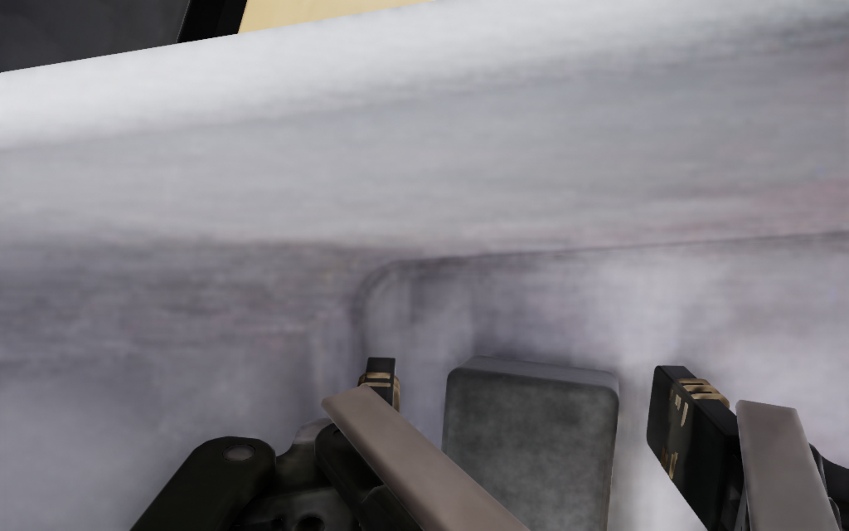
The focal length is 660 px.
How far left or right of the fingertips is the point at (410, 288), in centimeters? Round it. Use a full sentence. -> Seen from the wrist camera, the point at (410, 288) is offset from the fingertips by 3 cm left.
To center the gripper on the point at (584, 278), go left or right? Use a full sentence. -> In the photo, the point at (584, 278) is found to the right of the gripper.
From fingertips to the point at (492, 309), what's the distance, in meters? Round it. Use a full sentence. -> The straight-line distance between the gripper tips and the point at (492, 309) is 0.03 m.
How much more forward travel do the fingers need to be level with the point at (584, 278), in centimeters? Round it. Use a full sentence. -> The fingertips would come level with the point at (584, 278) after a forward move of 2 cm.
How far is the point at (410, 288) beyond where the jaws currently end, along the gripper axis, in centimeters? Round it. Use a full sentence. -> Looking down the gripper's axis, the fingertips are behind the point at (410, 288) by 3 cm.
